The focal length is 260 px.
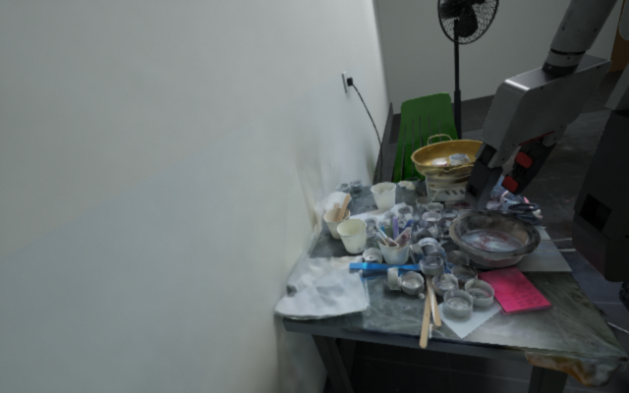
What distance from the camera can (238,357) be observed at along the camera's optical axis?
0.409 metres

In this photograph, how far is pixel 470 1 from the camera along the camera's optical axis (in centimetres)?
147.7

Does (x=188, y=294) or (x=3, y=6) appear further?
(x=188, y=294)

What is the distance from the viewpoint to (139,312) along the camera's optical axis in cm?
27.6

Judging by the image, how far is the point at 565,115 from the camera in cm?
46.2

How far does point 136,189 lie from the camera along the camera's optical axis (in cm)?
28.4

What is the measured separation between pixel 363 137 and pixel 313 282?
115.2cm

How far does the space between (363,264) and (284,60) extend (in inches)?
20.77

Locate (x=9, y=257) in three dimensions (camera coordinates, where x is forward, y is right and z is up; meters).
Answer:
(0.194, -0.227, -0.046)

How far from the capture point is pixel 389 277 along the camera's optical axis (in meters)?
0.484

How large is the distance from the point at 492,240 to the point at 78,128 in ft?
2.149

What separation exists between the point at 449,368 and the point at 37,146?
1063 millimetres

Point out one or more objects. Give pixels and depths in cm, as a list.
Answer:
- crumpled white tissue (331, 274): 57.6 cm
- small metal cup (435, 264): 51.0 cm
- standing fan (465, 12): 153.0 cm
- pink rectangular slab (509, 298): 42.2 cm
- metal pot (520, 232): 49.7 cm

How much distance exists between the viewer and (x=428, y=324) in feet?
1.382

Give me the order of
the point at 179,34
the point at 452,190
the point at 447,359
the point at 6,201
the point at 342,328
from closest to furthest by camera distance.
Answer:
the point at 6,201 < the point at 179,34 < the point at 342,328 < the point at 452,190 < the point at 447,359

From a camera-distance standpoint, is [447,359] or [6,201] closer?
[6,201]

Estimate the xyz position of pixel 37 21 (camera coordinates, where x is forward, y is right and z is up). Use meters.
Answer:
(0.220, -0.234, 0.148)

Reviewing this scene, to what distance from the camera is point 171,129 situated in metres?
0.332
